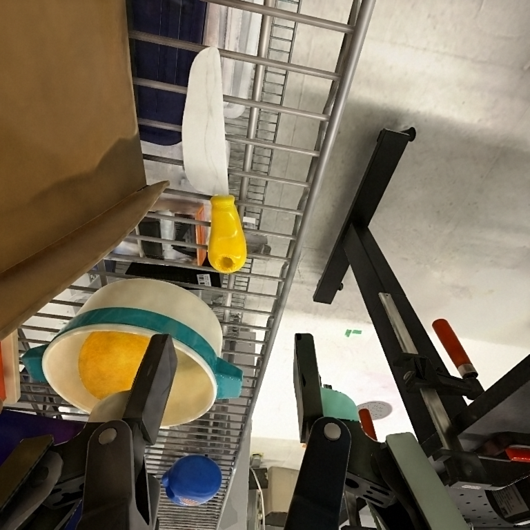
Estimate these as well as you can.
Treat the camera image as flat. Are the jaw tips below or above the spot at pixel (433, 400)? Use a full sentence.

The jaw tips appear above the spot at pixel (433, 400) in the camera image.

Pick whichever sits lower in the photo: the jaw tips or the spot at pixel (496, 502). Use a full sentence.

In the photo, the spot at pixel (496, 502) appears lower than the jaw tips.

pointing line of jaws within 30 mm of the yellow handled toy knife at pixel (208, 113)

no

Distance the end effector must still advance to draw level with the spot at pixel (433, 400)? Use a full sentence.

In the pointing direction, the distance still to close between the jaws and the spot at pixel (433, 400) is 92 mm.

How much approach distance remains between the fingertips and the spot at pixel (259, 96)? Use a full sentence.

The along-axis distance from the fingertips to the spot at pixel (259, 96) works out to 97 mm.

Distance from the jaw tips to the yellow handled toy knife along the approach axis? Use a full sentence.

For the fingertips to be even with the yellow handled toy knife, the arm must advance 90 mm.

